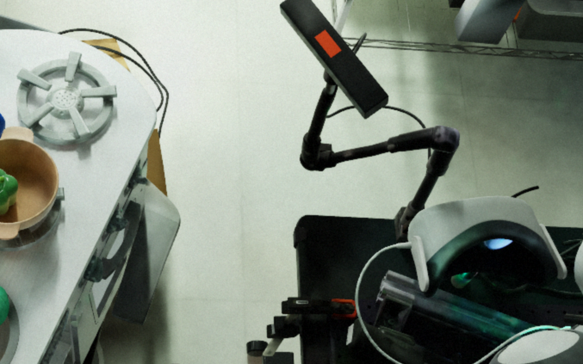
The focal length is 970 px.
Estimate the distance between the camera and the point at (346,274). In centimetres, please. No need to be exact. Answer in JSON.
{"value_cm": 145}
Estimate the distance between the camera and the headset at (484,237). In centimetres, please. No need to be exact. Answer in JSON.
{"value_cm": 132}
Estimate the distance between the camera and the point at (474,297). In centimetres, please. No need to be exact. Answer in JSON.
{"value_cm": 147}
Estimate the distance between the camera and the point at (120,206). In centimetres, please. No need to be exact. Answer in JSON.
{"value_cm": 135}
Estimate the distance between the camera and the point at (223,173). In centimetres, please. No need to be exact. Answer in JSON.
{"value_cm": 236}
